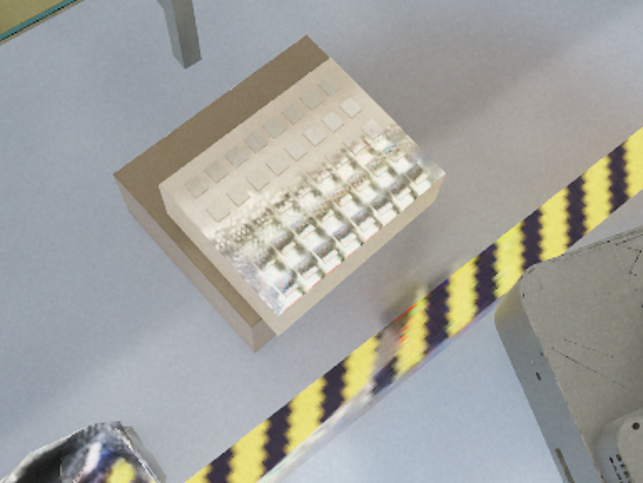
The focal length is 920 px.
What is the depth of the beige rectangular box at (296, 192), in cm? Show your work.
Real span ≈ 36.6 cm
Opposite edges: (213, 264), (387, 114)
Apparent span = √((387 - 213)² + (264 - 114)²) = 230 px
Distance = focal length × real span / apparent span = 920 × 36.6 / 230 = 146.4 cm
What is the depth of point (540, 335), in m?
1.463
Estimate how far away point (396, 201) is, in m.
1.453
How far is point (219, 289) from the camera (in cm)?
148.5
